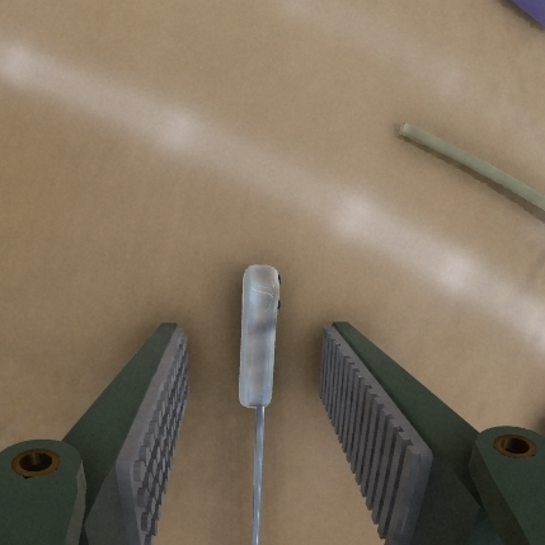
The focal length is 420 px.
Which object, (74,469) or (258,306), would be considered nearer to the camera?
(74,469)

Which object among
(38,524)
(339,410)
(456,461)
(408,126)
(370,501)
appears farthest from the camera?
(408,126)

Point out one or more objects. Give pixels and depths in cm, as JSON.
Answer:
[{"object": "spoon", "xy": [258, 362], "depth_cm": 10.7}]

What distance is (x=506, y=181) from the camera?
0.396 feet

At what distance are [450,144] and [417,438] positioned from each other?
9.5 cm

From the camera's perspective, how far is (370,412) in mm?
76

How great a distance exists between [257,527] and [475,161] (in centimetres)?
13.0

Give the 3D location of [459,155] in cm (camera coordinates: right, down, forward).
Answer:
(5.9, -3.5, 12.0)

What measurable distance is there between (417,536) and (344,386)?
0.139ft

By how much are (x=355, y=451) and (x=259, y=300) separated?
1.64 inches

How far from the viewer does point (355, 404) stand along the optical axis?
0.09 metres

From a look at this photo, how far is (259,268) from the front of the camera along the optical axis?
4.12 inches

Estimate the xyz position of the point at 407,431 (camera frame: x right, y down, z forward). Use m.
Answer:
(0.021, 0.025, 0.061)

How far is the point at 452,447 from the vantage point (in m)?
0.05

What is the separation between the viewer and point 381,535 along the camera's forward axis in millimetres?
62

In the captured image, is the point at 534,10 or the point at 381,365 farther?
the point at 534,10

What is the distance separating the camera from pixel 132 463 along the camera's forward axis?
0.05m

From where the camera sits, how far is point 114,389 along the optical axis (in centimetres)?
7.1
